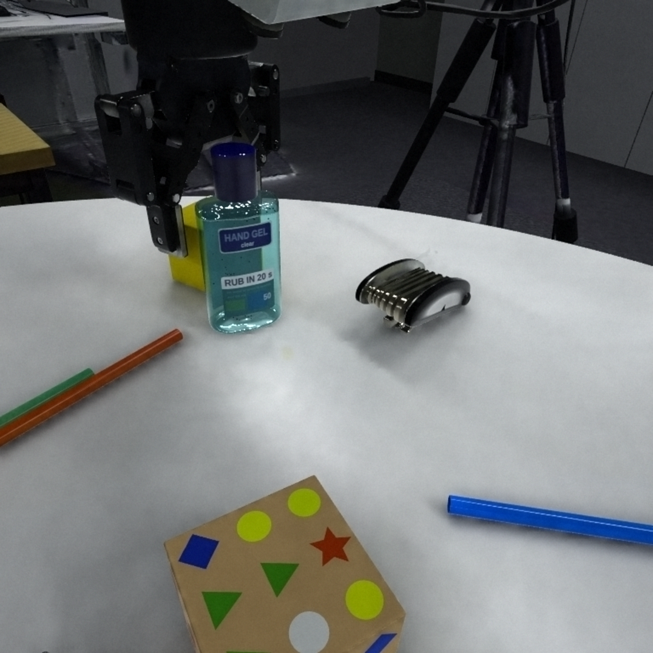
What distance is the blue stick at pixel 481,511 from the camera at? No need to be exact. Reply in plain English.
=> Maybe 0.22 meters.
What distance is the green stick at pixel 59,390 from the camera at? No need to be exact. Reply in plain English.
=> Maybe 0.28 meters.
What distance is the orange stick at pixel 157,348 from the camera at? No need to be exact. Reply in plain English.
=> Maybe 0.31 meters.
What distance is the teal bottle at pixel 232,231 from the camera at? No need to be exact. Reply in plain English.
=> Maybe 0.29 meters.
What distance is the spot at pixel 252,226 from the camera at? No need to be exact. Reply in plain English.
=> Maybe 0.29 meters.
What distance is the spot at pixel 594,447 from the camera at? No need to be exact. Reply in plain English.
=> Maybe 0.26 meters.
camera distance: the spot at pixel 605,323 less than the spot at pixel 422,446?
=> no
